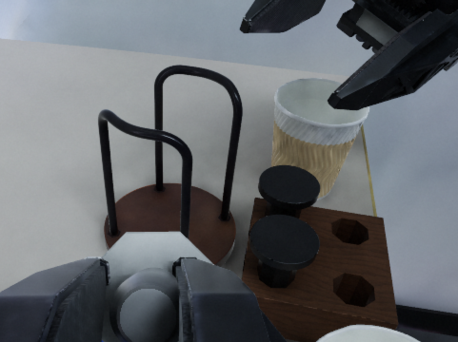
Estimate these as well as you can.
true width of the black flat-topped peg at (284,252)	42 mm
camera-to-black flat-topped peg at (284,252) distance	265 mm
